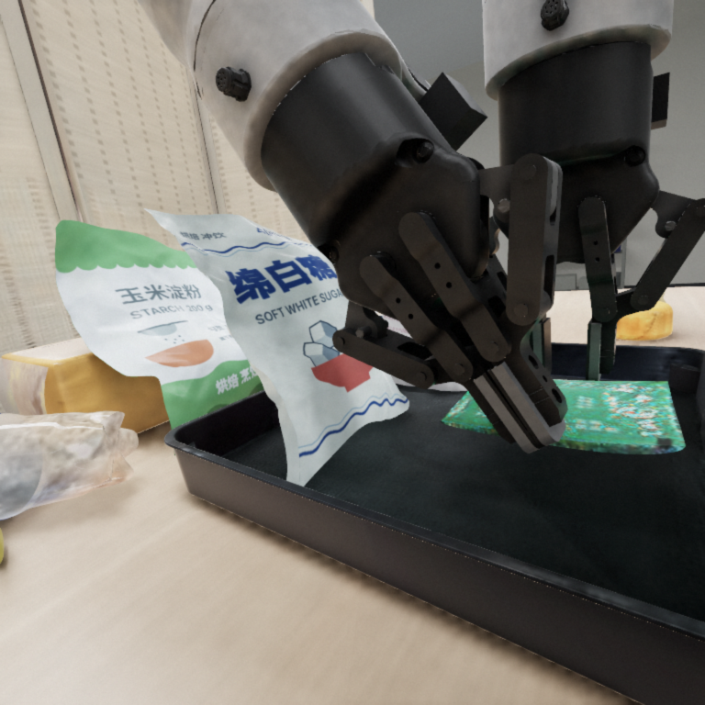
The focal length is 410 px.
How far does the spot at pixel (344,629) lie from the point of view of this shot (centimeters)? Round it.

15

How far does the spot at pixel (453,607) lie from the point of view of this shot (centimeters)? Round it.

15

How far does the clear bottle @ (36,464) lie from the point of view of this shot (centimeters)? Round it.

22

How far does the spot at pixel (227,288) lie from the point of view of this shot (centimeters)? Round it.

23

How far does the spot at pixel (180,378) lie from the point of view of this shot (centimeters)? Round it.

31

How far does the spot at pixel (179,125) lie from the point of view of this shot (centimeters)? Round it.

100

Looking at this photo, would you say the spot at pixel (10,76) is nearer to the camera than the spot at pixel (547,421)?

No

